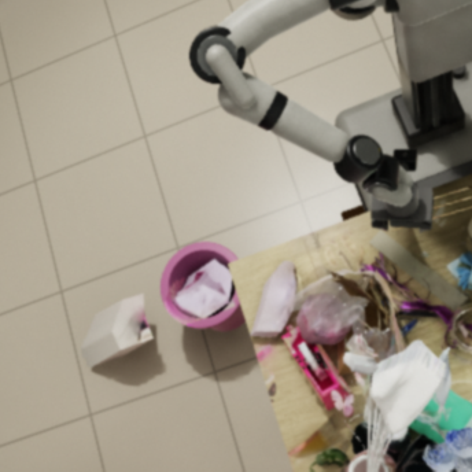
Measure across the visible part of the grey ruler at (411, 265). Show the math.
True span ≈ 21.3 cm
Edge pixels: (375, 236), (460, 304)
Span in the image = sqrt((460 - 375)^2 + (304 - 236)^2) = 109 px
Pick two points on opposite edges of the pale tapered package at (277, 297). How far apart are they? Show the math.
True span ≈ 15.9 cm
Edge pixels: (267, 336), (288, 260)
Span in the image = sqrt((288 - 267)^2 + (336 - 260)^2) = 79 px
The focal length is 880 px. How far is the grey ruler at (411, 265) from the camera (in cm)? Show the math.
Distance = focal length * true span / span in the image = 880 * 21.3 / 109 = 172.0 cm
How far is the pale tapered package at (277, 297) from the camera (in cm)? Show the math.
Distance = focal length * true span / span in the image = 880 * 15.9 / 79 = 177.1 cm
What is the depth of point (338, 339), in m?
1.660
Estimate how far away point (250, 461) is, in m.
2.449
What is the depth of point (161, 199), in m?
2.760
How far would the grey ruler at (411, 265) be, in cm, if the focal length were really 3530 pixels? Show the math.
Distance = focal length * true span / span in the image = 3530 * 21.3 / 109 = 689.8 cm
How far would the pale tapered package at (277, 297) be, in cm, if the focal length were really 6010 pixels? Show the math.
Distance = focal length * true span / span in the image = 6010 * 15.9 / 79 = 1209.6 cm
